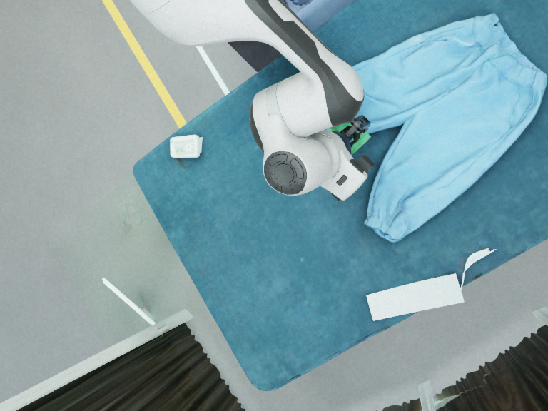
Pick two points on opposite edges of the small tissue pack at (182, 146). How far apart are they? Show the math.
Actual span ~ 8.4 cm
Edges: (169, 146), (201, 146)
Apparent span = 201 - 169 = 32 px
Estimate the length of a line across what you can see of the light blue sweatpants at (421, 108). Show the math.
Actual span ~ 35.9 cm
Edges: (378, 55), (479, 178)
Apparent span = sqrt((479 - 378)**2 + (178 - 55)**2) = 159 px
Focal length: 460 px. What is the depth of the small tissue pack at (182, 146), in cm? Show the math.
Distance = focal length * actual span / apparent span = 460 * 8.4 / 32 = 120.8 cm
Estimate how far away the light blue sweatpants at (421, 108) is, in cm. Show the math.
Distance = focal length * actual span / apparent span = 460 * 35.9 / 159 = 103.9 cm
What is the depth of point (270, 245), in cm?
115.3
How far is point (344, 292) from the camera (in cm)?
110.7
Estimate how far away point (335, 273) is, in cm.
111.3
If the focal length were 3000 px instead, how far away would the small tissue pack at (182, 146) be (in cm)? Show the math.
Distance = focal length * actual span / apparent span = 3000 * 8.4 / 32 = 787.5 cm
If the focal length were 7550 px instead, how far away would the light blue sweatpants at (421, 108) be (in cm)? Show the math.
Distance = focal length * actual span / apparent span = 7550 * 35.9 / 159 = 1704.7 cm
